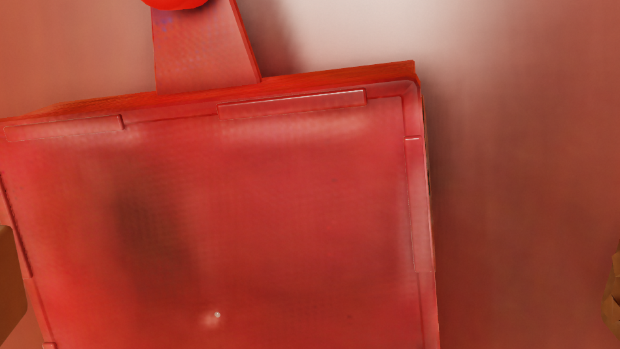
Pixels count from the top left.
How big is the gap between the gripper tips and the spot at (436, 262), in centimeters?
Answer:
7.2 cm
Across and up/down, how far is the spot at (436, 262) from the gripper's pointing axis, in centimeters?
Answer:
Right 3.2 cm, then down 3.2 cm
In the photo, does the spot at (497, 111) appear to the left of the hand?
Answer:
No
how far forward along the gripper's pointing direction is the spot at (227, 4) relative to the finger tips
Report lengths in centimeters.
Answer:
3.8 cm
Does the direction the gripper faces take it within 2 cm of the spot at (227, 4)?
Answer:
No
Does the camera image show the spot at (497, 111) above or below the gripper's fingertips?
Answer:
Above
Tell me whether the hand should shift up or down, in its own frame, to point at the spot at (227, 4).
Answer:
Up
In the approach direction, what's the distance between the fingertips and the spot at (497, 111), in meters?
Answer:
0.055 m
